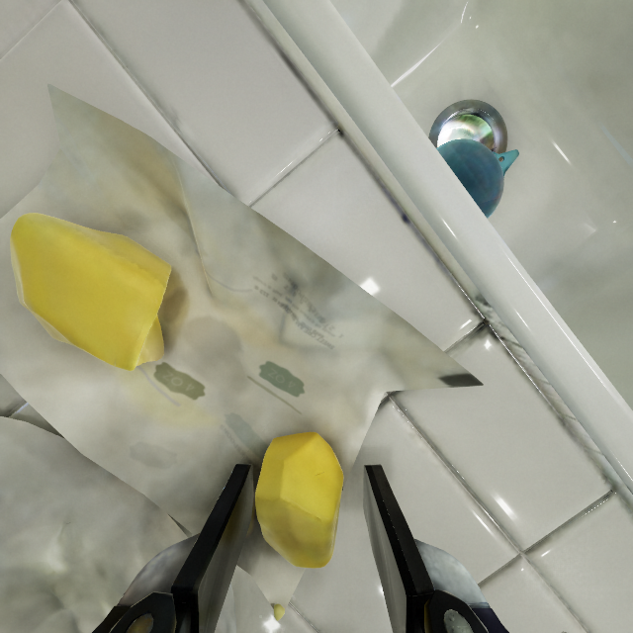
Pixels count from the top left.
**Question:** Tell me the distance from the viewpoint to the spot at [65, 42]. Report lengths in centimetres. Tell me briefly.
**Answer:** About 8.0 cm from the camera.

**Question:** Estimate the real-world distance between the yellow chunk at pixel [308, 488] and the spot at [155, 322]. Report lengths in centimetres. Tell me briefly.
**Answer:** About 8.9 cm.

**Question:** Depth to the yellow chunk at pixel [308, 488], please. Report lengths in centimetres. Answer in a sentence.
**Answer:** That's 6.6 cm.

